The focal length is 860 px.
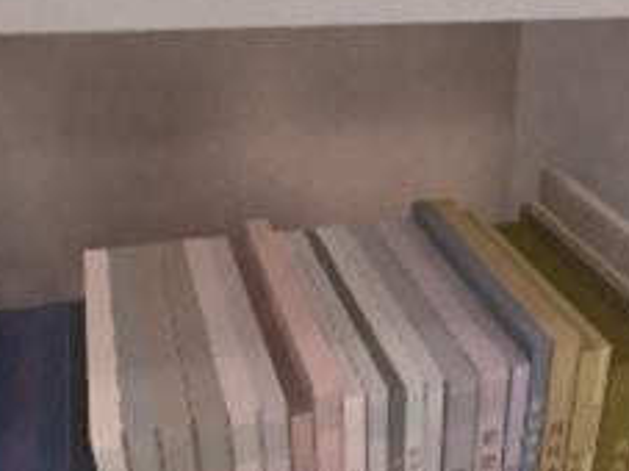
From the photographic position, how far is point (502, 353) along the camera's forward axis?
37.0 centimetres

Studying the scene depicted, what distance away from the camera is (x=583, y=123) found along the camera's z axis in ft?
1.569

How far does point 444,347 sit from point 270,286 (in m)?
0.093

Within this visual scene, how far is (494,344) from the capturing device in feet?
1.238

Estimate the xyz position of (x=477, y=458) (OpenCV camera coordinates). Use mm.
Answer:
(73, 101, 377)

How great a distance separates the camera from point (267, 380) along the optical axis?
358mm

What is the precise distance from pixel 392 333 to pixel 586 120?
18.3cm

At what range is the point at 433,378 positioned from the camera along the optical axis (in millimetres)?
355

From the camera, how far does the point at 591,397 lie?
37.8cm

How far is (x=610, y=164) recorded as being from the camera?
0.453 meters

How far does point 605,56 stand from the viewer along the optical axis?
44.8cm

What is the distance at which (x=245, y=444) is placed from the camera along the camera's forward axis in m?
0.345

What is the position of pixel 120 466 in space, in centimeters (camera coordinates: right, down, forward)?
(-7.2, 8.8, 33.6)

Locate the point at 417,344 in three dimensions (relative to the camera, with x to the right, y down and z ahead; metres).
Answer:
(0.046, 0.049, 0.380)
